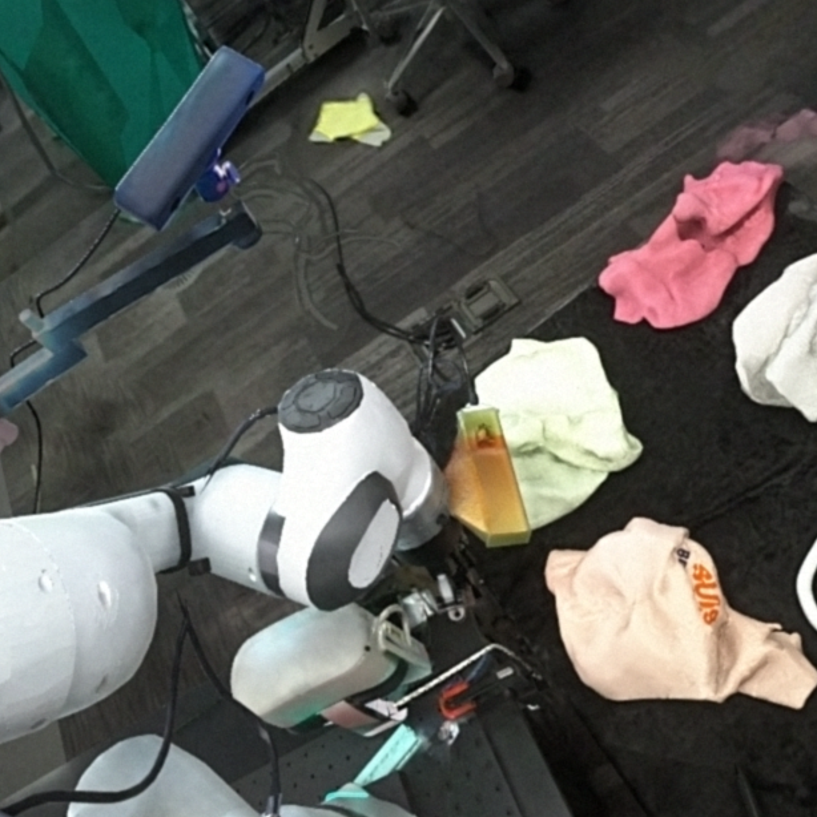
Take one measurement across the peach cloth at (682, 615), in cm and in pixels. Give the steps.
Physical span ≈ 17.0 cm
Edge pixels: (678, 698), (687, 529)
Span in pixels = √((687 − 678)² + (698 − 529)²) = 169 px
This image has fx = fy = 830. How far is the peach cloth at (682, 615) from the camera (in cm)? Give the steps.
Depth = focal length × physical span ÷ span in pixels = 830 × 17.0 ÷ 169 = 83.5 cm
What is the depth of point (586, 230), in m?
2.217
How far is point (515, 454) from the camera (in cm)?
99.6
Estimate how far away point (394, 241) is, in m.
2.486
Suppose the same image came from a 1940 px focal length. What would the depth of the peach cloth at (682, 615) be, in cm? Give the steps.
Depth = focal length × physical span ÷ span in pixels = 1940 × 17.0 ÷ 169 = 195.1 cm
